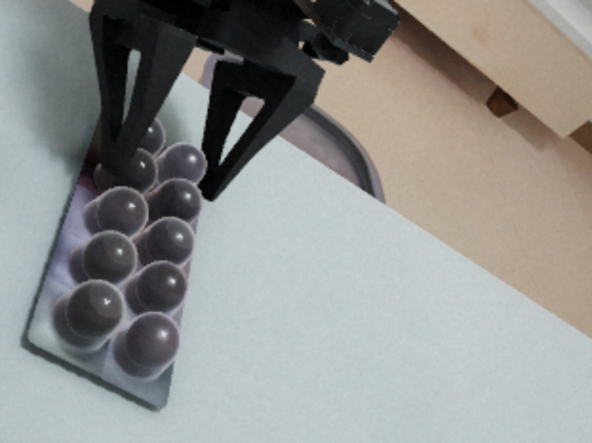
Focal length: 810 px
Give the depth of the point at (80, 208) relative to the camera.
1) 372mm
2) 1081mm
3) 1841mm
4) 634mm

1

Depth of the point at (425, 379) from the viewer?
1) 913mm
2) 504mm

2

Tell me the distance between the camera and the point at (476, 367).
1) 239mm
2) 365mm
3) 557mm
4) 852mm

3

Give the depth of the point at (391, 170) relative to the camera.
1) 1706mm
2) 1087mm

1

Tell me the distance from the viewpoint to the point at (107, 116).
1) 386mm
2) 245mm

1

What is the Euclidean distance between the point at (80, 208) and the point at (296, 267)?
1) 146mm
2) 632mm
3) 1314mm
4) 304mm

1

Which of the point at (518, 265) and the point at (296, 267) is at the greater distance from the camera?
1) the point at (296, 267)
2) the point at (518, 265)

2

